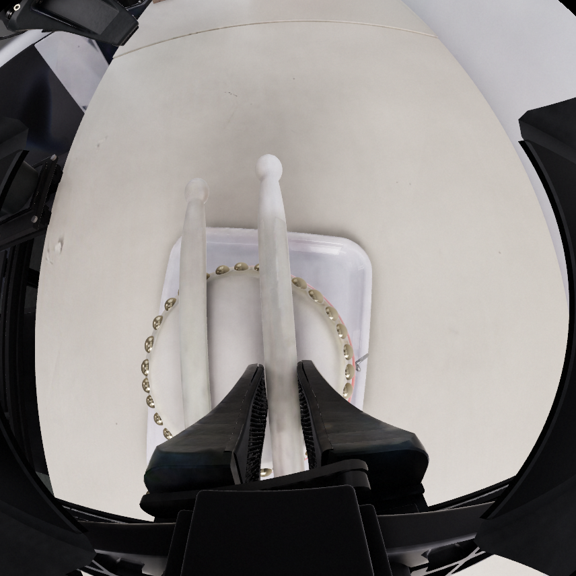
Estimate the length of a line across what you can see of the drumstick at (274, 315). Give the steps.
Actual span ~ 1.4 cm
Edges: (261, 316), (293, 314)
Apparent span = sqrt((293 - 261)**2 + (316 - 314)**2) = 32 px
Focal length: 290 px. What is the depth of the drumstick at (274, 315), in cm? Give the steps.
Depth = focal length * actual span / apparent span = 290 * 1.4 / 32 = 12.7 cm
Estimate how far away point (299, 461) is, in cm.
11.3
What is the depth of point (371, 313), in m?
0.264
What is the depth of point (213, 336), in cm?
14.9
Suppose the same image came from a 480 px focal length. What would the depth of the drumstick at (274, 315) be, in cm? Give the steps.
Depth = focal length * actual span / apparent span = 480 * 1.4 / 32 = 21.0 cm
